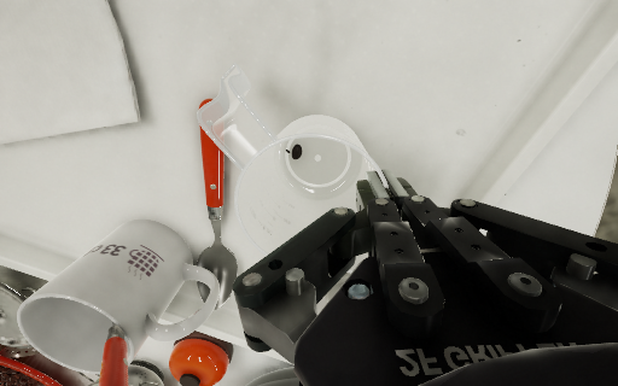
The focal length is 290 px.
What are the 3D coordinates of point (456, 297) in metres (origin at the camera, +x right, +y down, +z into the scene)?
(0.040, 0.028, 0.076)

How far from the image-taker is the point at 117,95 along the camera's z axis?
20.7 centimetres

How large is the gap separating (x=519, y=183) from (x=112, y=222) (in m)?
0.357

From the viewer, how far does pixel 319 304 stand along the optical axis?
0.255 meters

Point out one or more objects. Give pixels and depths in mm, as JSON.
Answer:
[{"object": "white mug", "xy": [118, 267], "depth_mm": 209}, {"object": "clear plastic container", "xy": [310, 183], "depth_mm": 234}, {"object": "red plate", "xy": [31, 372], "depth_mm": 356}, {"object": "red handled utensil", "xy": [115, 350], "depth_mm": 162}]

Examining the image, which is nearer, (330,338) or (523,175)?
(330,338)

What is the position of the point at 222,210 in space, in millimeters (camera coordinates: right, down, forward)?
(-77, 16, 254)

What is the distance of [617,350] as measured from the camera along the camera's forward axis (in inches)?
1.36

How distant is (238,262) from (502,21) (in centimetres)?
27.7

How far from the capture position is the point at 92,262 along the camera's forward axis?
0.207m

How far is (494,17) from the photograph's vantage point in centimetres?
17.7

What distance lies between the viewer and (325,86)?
20.2 centimetres

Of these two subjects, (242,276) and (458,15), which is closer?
(242,276)

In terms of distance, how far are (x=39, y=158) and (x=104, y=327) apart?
0.155 meters

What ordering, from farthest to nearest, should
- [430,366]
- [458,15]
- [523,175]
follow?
[523,175], [458,15], [430,366]

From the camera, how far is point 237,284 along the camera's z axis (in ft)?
0.278

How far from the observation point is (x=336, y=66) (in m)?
0.196
